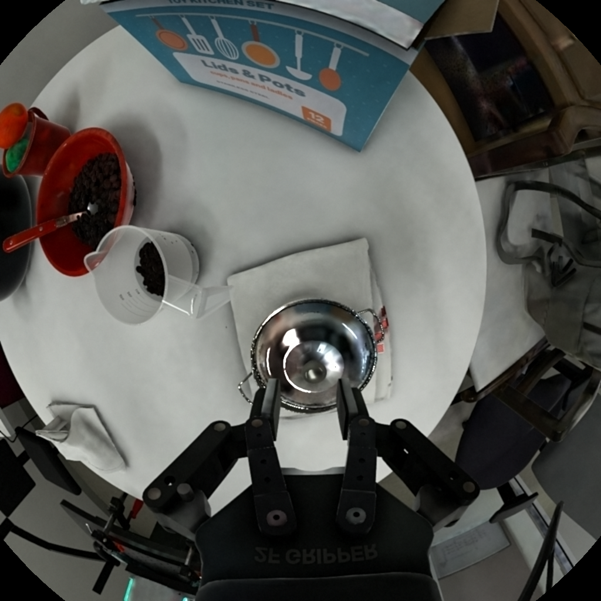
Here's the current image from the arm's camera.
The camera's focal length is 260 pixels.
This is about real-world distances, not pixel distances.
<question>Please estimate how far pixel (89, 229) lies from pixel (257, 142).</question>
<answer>Pixel (257, 142) lies at a distance from pixel (89, 229) of about 216 mm.</answer>
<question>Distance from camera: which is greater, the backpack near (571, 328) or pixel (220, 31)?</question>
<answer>Of the two, the backpack near (571, 328) and pixel (220, 31), the farther is the backpack near (571, 328).</answer>
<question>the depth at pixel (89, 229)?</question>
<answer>Pixel (89, 229) sits 230 mm from the camera.</answer>
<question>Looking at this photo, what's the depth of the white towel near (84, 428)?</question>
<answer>Along the camera's viewing axis, the white towel near (84, 428) is 304 mm out.</answer>
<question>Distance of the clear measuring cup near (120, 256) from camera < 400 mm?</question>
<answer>Yes.</answer>
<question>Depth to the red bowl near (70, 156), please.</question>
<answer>Looking through the camera, the red bowl near (70, 156) is about 190 mm away.</answer>
